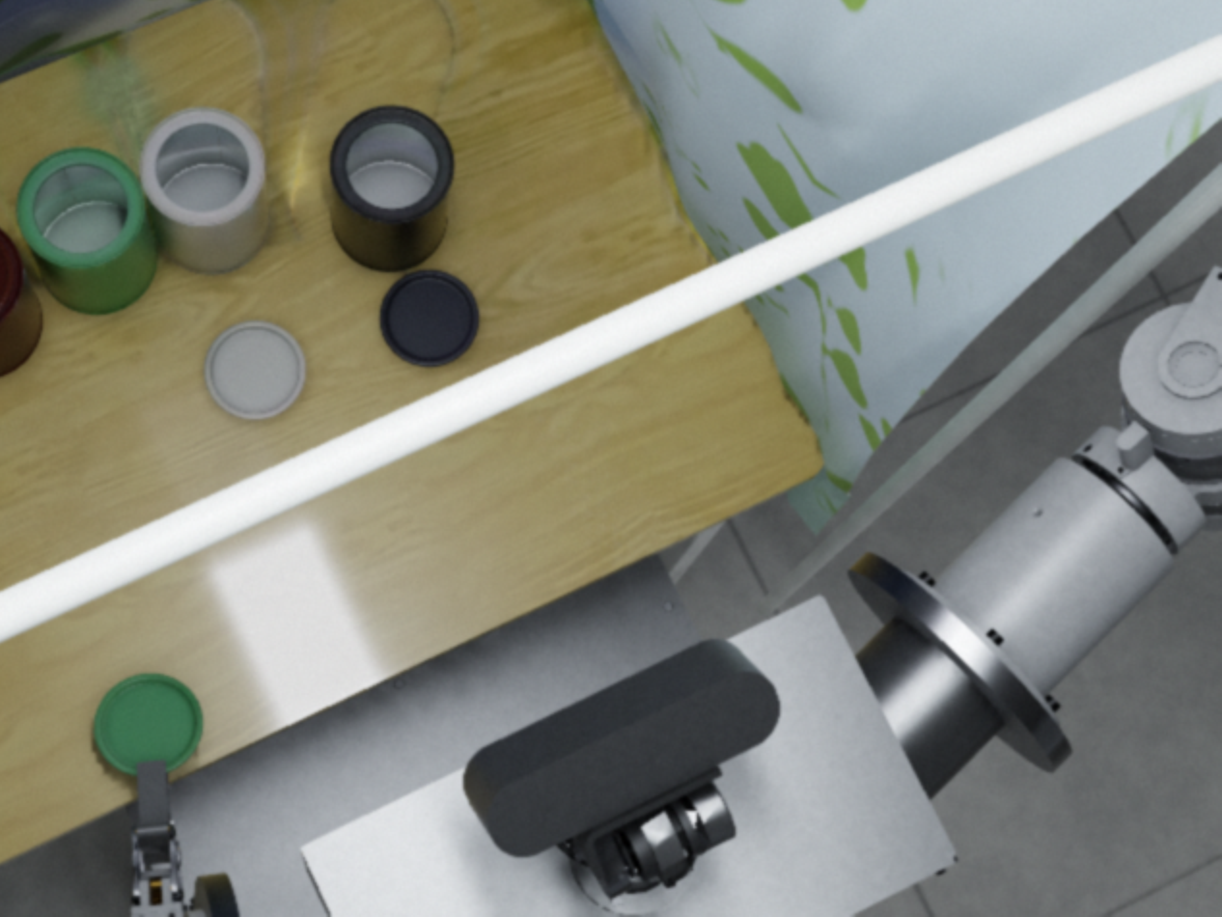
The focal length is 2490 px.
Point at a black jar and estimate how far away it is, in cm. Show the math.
Location: (375, 172)
Edges: (332, 188), (449, 188)
Apparent size = 449 − 332 = 117 px
True size ≈ 9.6 cm
Distance = focal length × true size ÷ apparent size = 2490 × 9.6 ÷ 117 = 204.3 cm
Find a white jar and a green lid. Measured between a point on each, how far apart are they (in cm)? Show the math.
White jar: at (201, 180), depth ≈ 217.3 cm
Green lid: at (132, 709), depth ≈ 201.6 cm
Offset across the image ≈ 44.2 cm
Depth offset = 217.3 − 201.6 = 15.7 cm
Distance = √(offset across the image² + depth offset²) = √(44.2² + 15.7²) = 46.9 cm
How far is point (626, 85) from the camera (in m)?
2.220
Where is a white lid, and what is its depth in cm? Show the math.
Location: (248, 375)
Edges: (220, 405), (291, 334)
Apparent size = √((291 − 220)² + (405 − 334)²) = 100 px
True size ≈ 8.7 cm
Distance = focal length × true size ÷ apparent size = 2490 × 8.7 ÷ 100 = 216.6 cm
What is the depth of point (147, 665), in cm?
206.9
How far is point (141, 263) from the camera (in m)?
2.086
